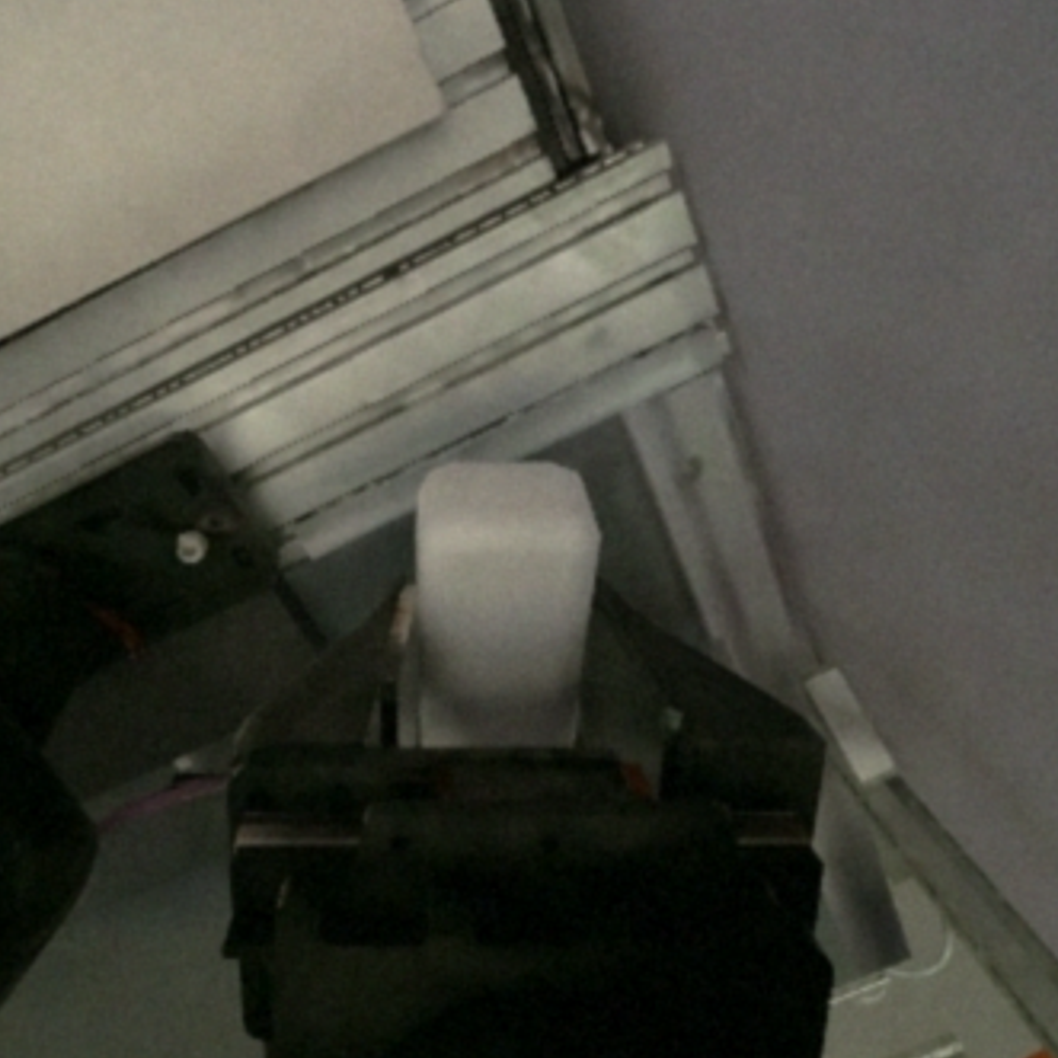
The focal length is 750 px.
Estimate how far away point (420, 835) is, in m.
0.100
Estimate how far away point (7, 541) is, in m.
0.275
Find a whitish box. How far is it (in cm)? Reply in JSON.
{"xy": [477, 532], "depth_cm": 15.6}
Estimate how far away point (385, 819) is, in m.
0.099
